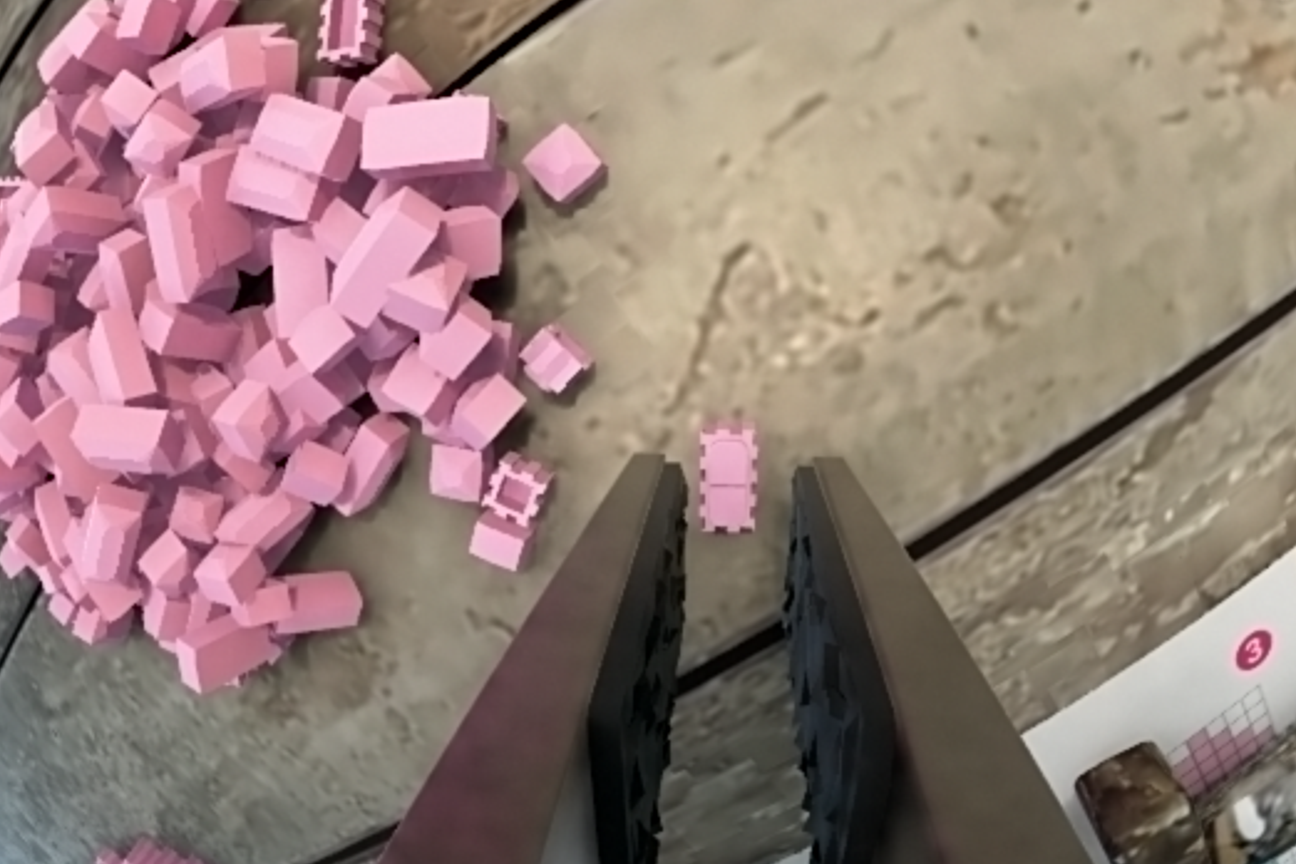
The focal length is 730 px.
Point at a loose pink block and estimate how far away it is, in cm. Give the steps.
Location: (723, 490)
Endpoints: (728, 419), (728, 531)
Size in pixels = 531 - 419 = 112 px
True size ≈ 1.6 cm
Depth = focal length × true size / size in pixels = 730 × 1.6 / 112 = 10.4 cm
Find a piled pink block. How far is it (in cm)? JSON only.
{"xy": [108, 361], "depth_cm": 7.5}
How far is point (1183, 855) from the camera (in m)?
0.109
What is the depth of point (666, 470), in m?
0.085
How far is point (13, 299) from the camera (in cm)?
6.8
